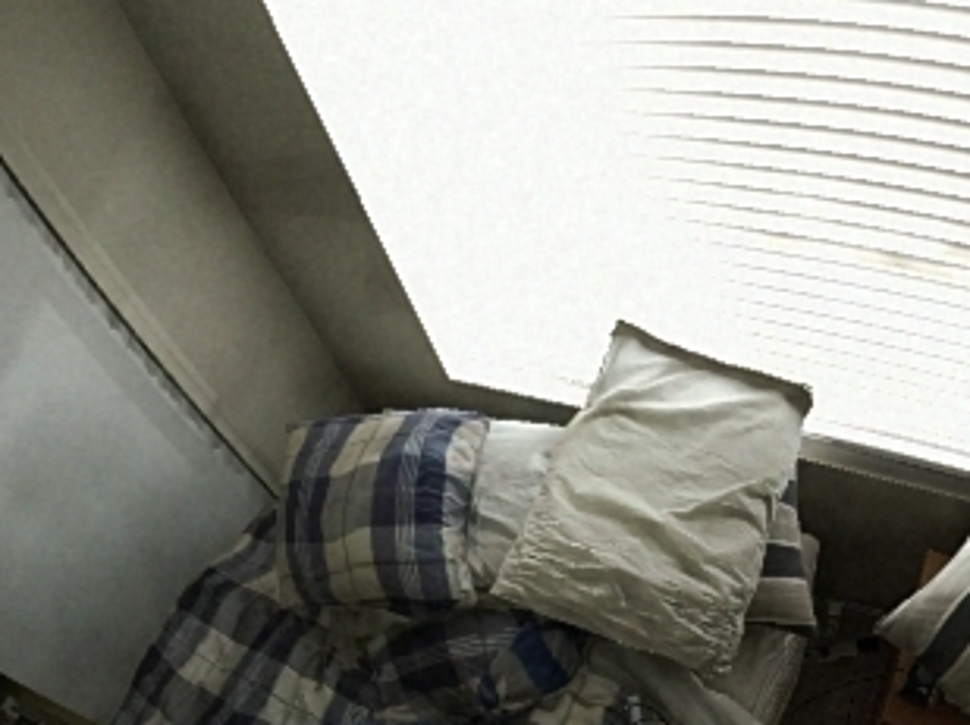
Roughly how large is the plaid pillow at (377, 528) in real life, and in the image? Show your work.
Real size ≈ 42.5 cm
Edge pixels: (372, 608), (386, 414)
Size in the image = √((386 - 372)² + (608 - 414)²) = 195 px
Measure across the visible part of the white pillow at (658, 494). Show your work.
Real size ≈ 44.6 cm
Edge pixels: (552, 456), (768, 533)
Size in the image = √((768 - 552)² + (533 - 456)²) = 229 px
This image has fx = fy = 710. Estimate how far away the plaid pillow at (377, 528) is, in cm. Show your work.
Depth = focal length × real size / size in the image = 710 × 42.5 / 195 = 154.7 cm
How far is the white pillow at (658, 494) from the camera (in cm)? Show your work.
Depth = focal length × real size / size in the image = 710 × 44.6 / 229 = 138.3 cm
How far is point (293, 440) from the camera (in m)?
1.737
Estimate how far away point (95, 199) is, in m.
1.474
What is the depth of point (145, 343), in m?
1.704
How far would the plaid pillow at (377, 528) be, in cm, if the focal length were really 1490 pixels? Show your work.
Depth = focal length × real size / size in the image = 1490 × 42.5 / 195 = 324.7 cm
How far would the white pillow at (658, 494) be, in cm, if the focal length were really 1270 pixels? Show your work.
Depth = focal length × real size / size in the image = 1270 × 44.6 / 229 = 247.3 cm
